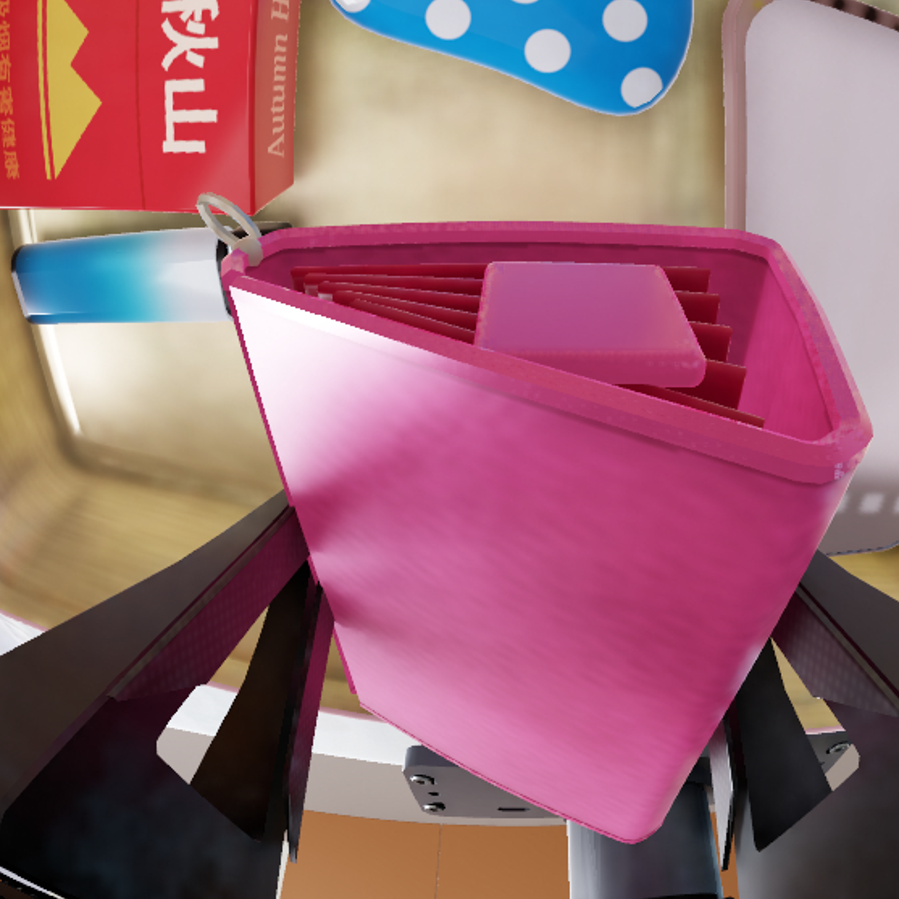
Please say distance from gripper finger tip until the red cigarette pack. Measure in centimetres.
Answer:
11.4 cm
how far till the fingertips are even with the blue gradient stick
Measure in centimetres.
Answer:
4.0 cm
Does the blue gradient stick lie left or right of the jaws?
Answer:
Left
